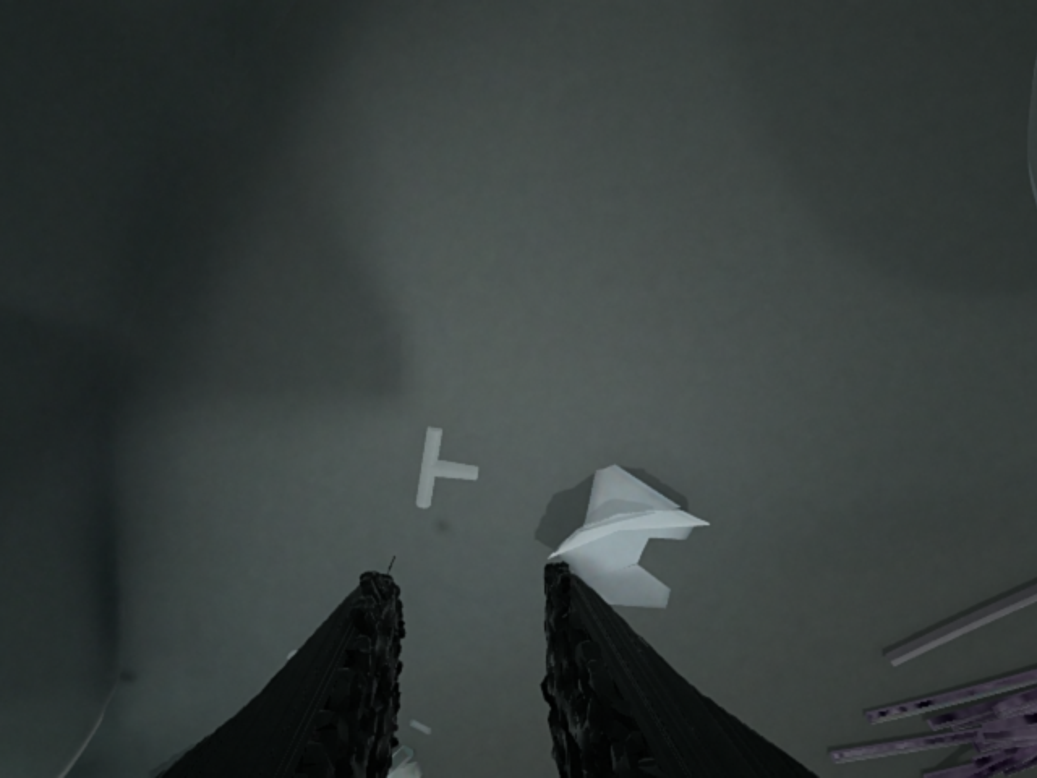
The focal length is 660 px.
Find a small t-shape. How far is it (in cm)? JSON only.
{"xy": [439, 469], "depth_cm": 14.0}
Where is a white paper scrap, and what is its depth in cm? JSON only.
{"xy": [595, 543], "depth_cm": 15.0}
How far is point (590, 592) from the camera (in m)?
0.08
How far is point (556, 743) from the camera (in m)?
0.09
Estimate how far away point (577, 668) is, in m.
0.07
